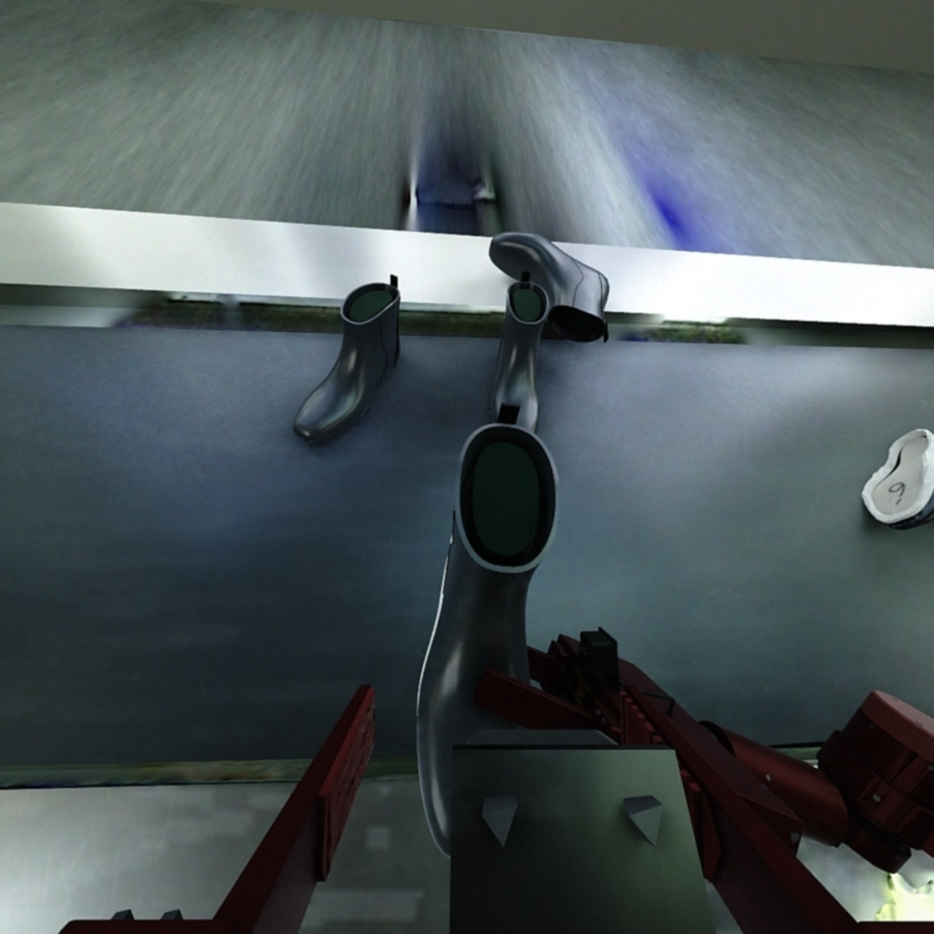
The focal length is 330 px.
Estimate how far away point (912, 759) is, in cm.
21.9
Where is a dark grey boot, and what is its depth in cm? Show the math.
Pixel: (367, 350)
Edge pixels: (325, 440), (393, 275)
Size in pixels = √((393 - 325)² + (440 - 275)²) = 178 px
Real size ≈ 28.2 cm
Distance = focal length × real size / size in pixels = 330 × 28.2 / 178 = 52.3 cm
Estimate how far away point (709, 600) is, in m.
0.455
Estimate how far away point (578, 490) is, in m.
0.517
